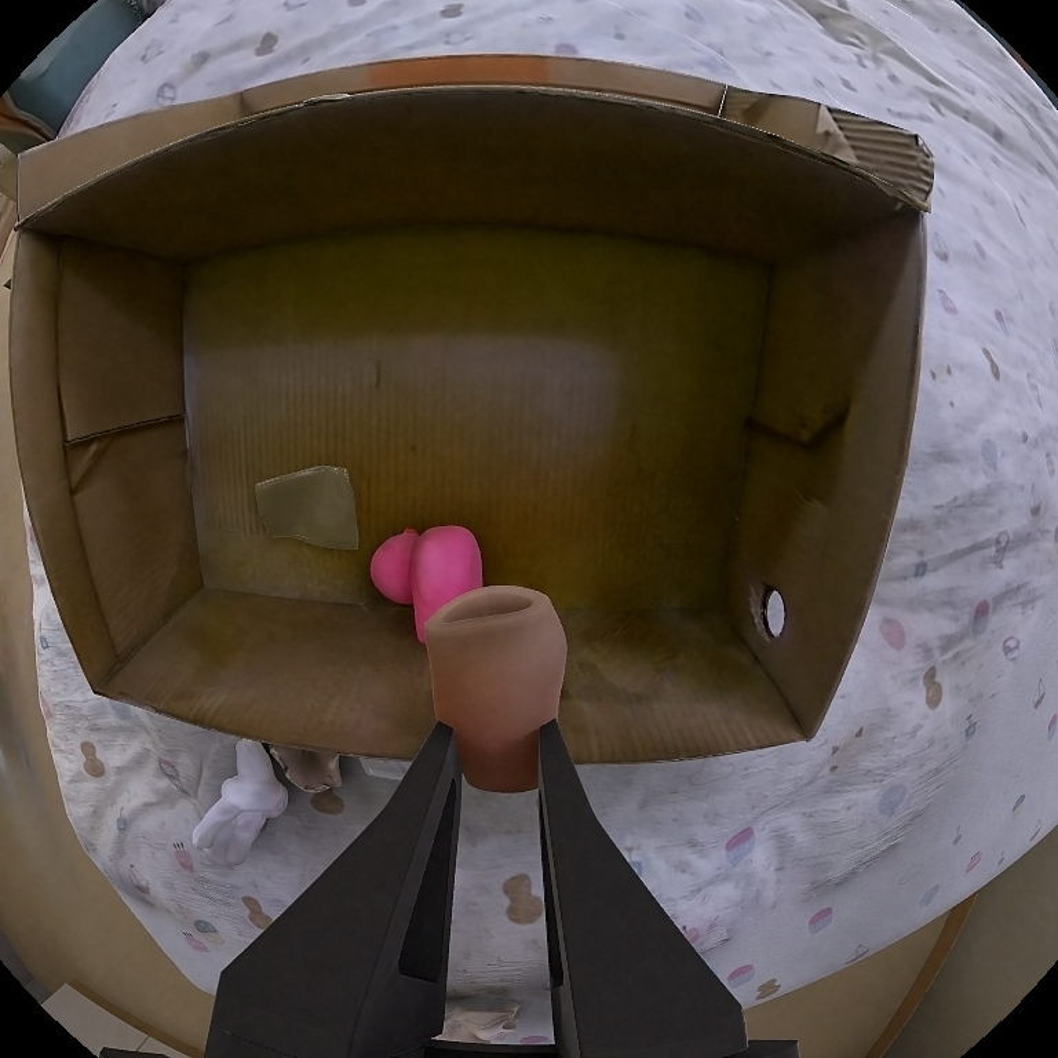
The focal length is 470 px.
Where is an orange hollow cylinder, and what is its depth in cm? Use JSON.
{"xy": [502, 708], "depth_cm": 8.7}
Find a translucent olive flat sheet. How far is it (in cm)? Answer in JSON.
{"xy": [285, 507], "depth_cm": 18.9}
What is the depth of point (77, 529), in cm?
12.1
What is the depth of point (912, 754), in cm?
19.5
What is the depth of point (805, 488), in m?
0.15
